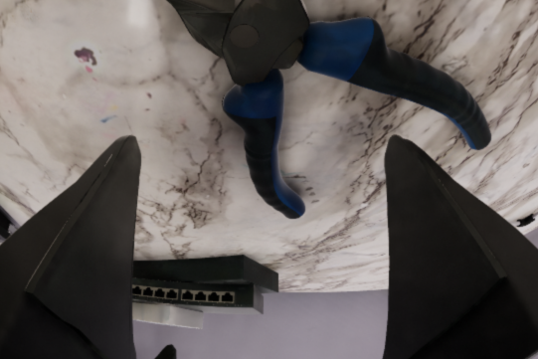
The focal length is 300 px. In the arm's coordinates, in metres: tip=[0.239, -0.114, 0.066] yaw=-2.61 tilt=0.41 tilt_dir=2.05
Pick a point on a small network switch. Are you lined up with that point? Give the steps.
Small network switch: at (153, 309)
Spot straight below the gripper: (264, 143)
Gap right in the image ~ -0.104 m
Gap up in the image ~ -0.243 m
Image right, in the arm's axes = (cos(yaw), sin(yaw)) = (cos(-2.61), sin(-2.61)) = (-0.862, -0.507)
Image up, in the arm's axes = (-sin(yaw), cos(yaw)) = (0.507, -0.862)
Move = gap right * image right + gap up * image up = -0.104 * (-0.862, -0.507) + (-0.243) * (0.507, -0.862) = (-0.034, 0.262) m
Target = tip + move = (0.239, -0.114) + (-0.034, 0.262) = (0.205, 0.148) m
Distance to move = sqrt((-0.034)**2 + 0.262**2) = 0.264 m
Lined up (within 0.02 m)? 0.264 >= 0.02, so no
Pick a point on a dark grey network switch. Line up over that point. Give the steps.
Dark grey network switch: at (198, 293)
Spot straight below the gripper: (264, 143)
Gap right in the image ~ -0.055 m
Gap up in the image ~ -0.233 m
Image right, in the arm's axes = (cos(yaw), sin(yaw)) = (cos(-2.61), sin(-2.61)) = (-0.862, -0.507)
Image up, in the arm's axes = (-sin(yaw), cos(yaw)) = (0.507, -0.862)
Move = gap right * image right + gap up * image up = -0.055 * (-0.862, -0.507) + (-0.233) * (0.507, -0.862) = (-0.071, 0.229) m
Target = tip + move = (0.239, -0.114) + (-0.071, 0.229) = (0.168, 0.115) m
Distance to move = sqrt((-0.071)**2 + 0.229**2) = 0.240 m
Lined up already (within 0.02 m)? 0.240 >= 0.02, so no
